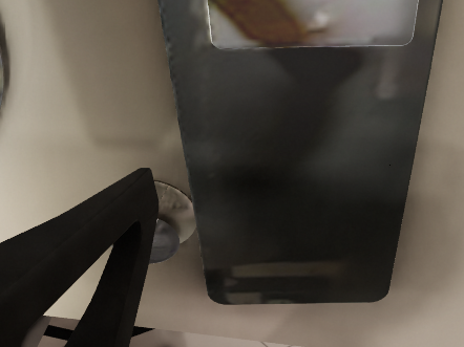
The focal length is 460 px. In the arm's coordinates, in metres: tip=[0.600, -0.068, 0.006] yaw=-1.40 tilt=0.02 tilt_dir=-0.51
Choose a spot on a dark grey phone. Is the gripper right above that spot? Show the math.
Dark grey phone: at (274, 132)
Going straight down, the gripper lands at: (313, 142)
Gap right in the image ≈ -0.011 m
Gap up in the image ≈ 0.004 m
Image right, in the arm's axes = (cos(yaw), sin(yaw)) = (cos(-1.40), sin(-1.40)) = (0.170, -0.985)
Image up, in the arm's axes = (-sin(yaw), cos(yaw)) = (0.985, 0.170)
Move = gap right × image right + gap up × image up = -0.011 × (0.170, -0.985) + 0.004 × (0.985, 0.170) = (0.002, 0.012) m
Goal = tip + move = (0.600, -0.068) + (0.002, 0.012) = (0.602, -0.056) m
Length of the move = √(0.002² + 0.012²) = 0.012 m
Lined up (within 0.02 m)? 0.012 < 0.02, so yes
